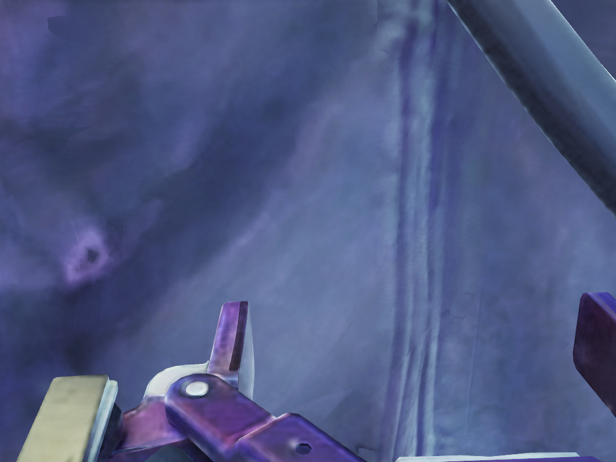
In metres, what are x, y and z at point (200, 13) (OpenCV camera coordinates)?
(-0.037, -0.074, 0.210)

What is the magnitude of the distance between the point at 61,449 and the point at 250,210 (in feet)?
0.488

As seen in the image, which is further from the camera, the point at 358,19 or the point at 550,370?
the point at 550,370

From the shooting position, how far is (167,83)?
216 mm

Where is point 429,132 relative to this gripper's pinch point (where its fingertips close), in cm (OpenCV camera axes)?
(2.0, -6.0, 6.5)

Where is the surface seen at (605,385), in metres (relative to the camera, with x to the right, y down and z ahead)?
(0.071, 0.037, 0.146)

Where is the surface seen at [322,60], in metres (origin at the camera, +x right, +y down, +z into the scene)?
(0.005, -0.062, 0.223)

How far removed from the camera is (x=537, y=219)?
245 millimetres

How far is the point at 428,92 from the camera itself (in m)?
0.232

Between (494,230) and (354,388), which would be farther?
(354,388)

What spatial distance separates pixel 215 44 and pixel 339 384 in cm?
15.0

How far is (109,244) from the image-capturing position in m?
0.244

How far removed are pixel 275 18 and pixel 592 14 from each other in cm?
10.9

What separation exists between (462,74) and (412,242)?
6.9 centimetres

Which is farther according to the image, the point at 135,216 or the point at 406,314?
the point at 406,314

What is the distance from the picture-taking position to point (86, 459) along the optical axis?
3.63 inches

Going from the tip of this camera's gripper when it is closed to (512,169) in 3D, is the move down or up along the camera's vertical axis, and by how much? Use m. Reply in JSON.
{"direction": "up", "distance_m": 0.046}

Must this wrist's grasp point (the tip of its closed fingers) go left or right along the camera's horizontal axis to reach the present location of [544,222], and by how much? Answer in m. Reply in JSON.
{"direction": "right", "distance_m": 0.067}

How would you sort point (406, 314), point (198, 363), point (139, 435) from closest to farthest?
1. point (139, 435)
2. point (198, 363)
3. point (406, 314)

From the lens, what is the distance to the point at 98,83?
0.667ft

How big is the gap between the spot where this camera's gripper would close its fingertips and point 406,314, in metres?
0.094

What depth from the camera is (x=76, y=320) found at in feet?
0.805

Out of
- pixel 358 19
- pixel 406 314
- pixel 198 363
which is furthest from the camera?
pixel 406 314

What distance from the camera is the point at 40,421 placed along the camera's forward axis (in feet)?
0.323

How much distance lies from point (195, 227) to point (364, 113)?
0.077 metres

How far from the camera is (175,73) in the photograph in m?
0.215

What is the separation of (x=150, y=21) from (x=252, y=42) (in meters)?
0.037
